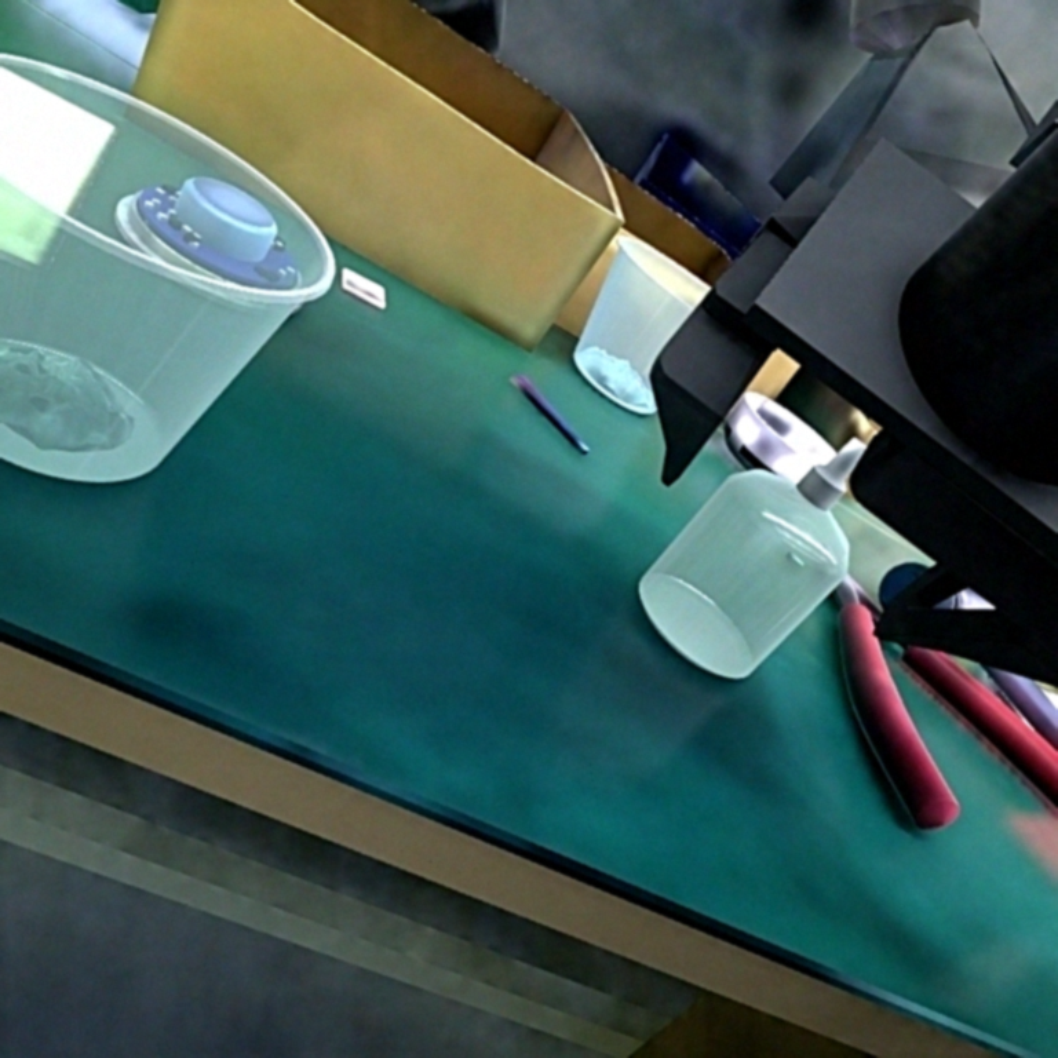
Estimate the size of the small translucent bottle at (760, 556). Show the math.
Actual size ≈ 5.8 cm
Opposite edges: (679, 652), (808, 501)
Size in the image = √((808 - 679)² + (652 - 501)²) = 199 px
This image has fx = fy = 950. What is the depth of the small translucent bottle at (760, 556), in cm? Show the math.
Depth = focal length × actual size / size in the image = 950 × 5.8 / 199 = 27.7 cm
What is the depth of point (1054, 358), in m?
0.16
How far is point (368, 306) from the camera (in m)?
0.36
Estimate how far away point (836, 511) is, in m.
0.52
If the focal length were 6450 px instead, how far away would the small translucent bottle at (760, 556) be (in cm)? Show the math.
Depth = focal length × actual size / size in the image = 6450 × 5.8 / 199 = 188.0 cm
